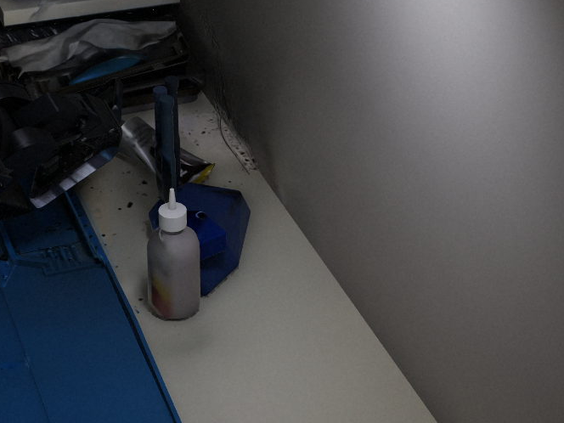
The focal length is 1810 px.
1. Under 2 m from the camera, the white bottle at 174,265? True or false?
true
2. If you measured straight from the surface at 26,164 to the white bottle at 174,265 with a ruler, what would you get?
0.14 m
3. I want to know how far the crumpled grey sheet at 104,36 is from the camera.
1.52 m
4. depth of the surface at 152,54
1.54 m
